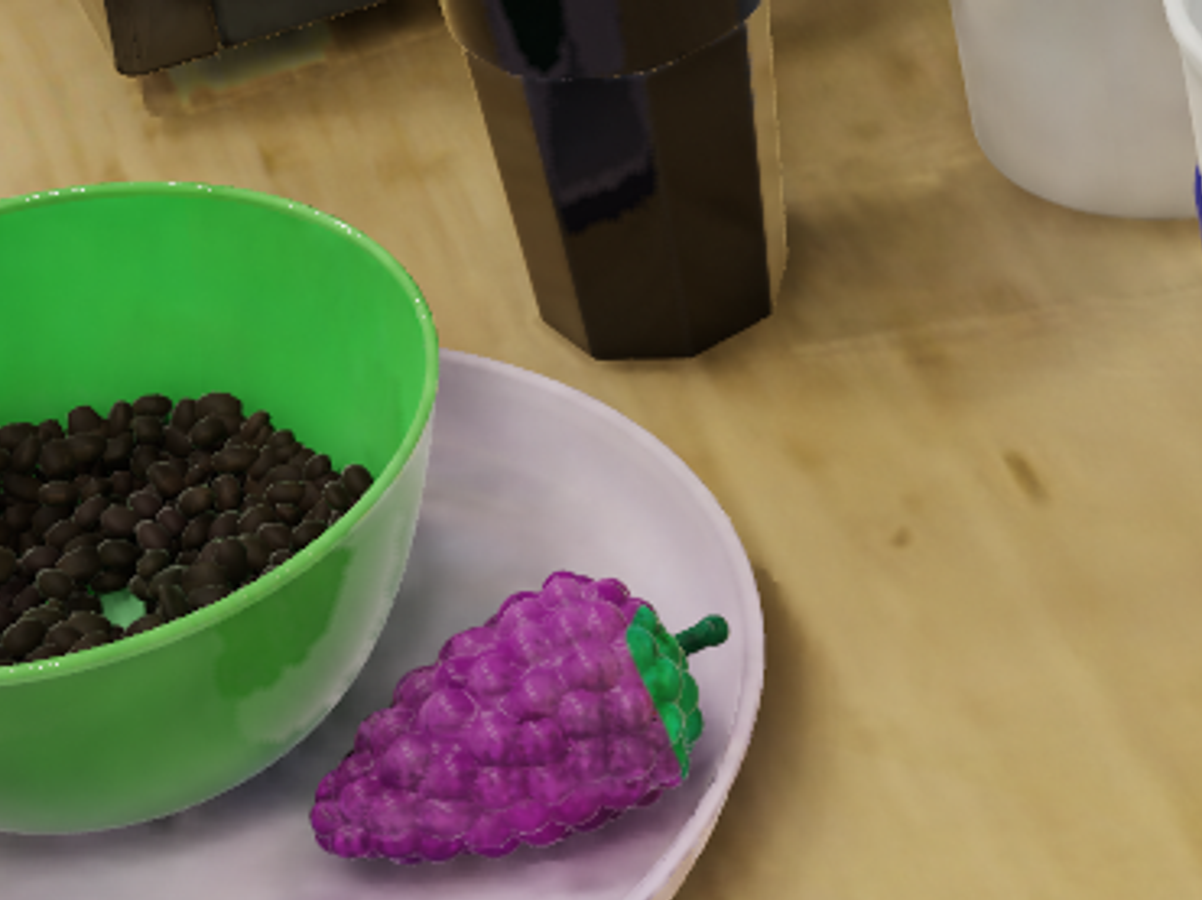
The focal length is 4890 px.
**Question:** How wide does the purple toy food measure (millimetres)?
**Answer:** Just about 43mm.

**Question:** Before I go further, how long is the purple toy food (millimetres)?
**Answer:** 88mm, roughly.

**Question:** The purple toy food is how far from the camera (millimetres)?
**Answer:** Approximately 905mm.

